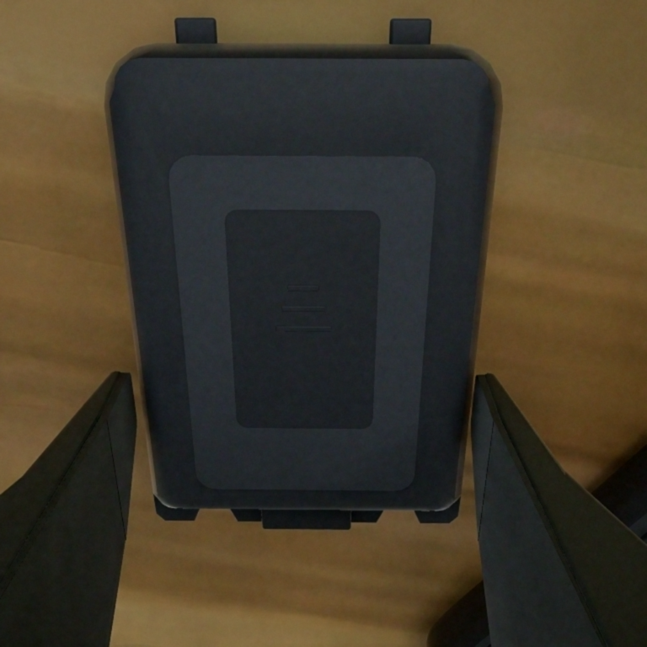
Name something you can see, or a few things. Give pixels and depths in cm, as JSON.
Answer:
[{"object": "black back cover", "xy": [287, 302], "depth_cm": 10.7}]

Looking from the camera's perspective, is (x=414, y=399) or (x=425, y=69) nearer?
(x=425, y=69)

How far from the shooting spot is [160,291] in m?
0.106

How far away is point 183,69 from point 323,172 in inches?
0.93

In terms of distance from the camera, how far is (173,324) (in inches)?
4.28

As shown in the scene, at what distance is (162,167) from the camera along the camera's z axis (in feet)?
0.322

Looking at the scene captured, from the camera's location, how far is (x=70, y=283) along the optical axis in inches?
6.43

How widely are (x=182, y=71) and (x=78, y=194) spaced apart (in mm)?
70

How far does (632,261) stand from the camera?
0.535 feet

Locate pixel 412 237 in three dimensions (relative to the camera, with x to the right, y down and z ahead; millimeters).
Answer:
(13, -13, 103)

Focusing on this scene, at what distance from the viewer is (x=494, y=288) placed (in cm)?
16.6

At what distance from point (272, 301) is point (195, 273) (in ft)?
0.042

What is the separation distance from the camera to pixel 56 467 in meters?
0.093

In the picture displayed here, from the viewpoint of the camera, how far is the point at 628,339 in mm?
173

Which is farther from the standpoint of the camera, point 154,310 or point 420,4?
point 420,4

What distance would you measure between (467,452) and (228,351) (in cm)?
10.1

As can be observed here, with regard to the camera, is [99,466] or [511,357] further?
[511,357]

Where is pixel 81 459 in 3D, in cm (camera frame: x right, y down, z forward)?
(-3.4, 1.9, 9.5)
